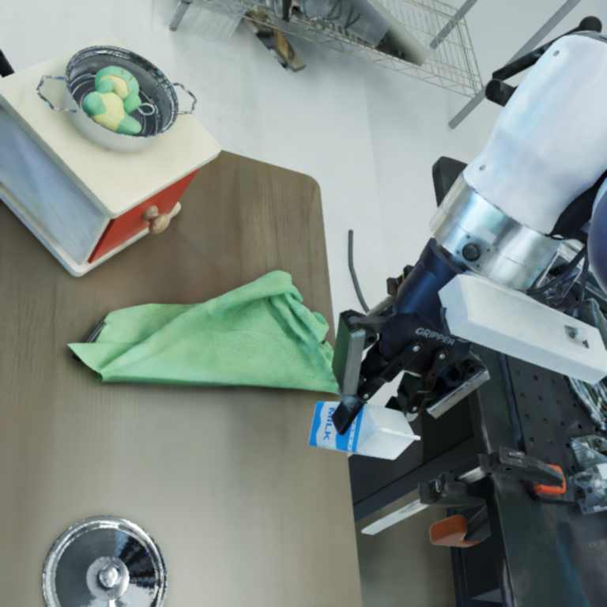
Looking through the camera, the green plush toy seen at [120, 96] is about 715 millimetres away.
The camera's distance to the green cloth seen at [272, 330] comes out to 826 millimetres.
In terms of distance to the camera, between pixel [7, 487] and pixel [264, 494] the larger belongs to pixel [264, 494].
